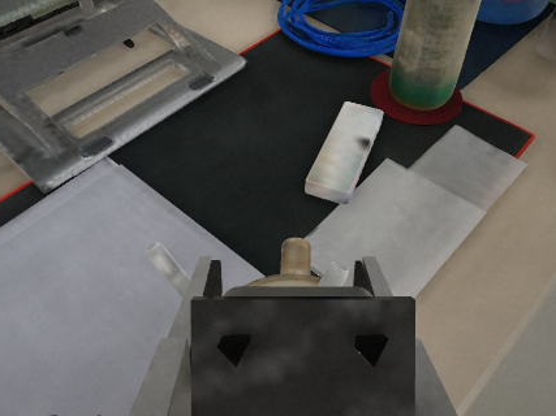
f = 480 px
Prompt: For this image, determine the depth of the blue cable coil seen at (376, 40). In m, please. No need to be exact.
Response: Approximately 0.50 metres.

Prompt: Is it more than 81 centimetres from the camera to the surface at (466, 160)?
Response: no

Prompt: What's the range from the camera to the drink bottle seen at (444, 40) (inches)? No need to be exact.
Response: Roughly 15 inches.

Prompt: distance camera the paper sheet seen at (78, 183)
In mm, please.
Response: Somewhere near 384 millimetres.

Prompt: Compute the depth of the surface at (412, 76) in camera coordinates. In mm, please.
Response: That's 410 millimetres.

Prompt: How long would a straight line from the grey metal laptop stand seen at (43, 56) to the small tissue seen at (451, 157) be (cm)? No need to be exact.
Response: Around 37 centimetres.

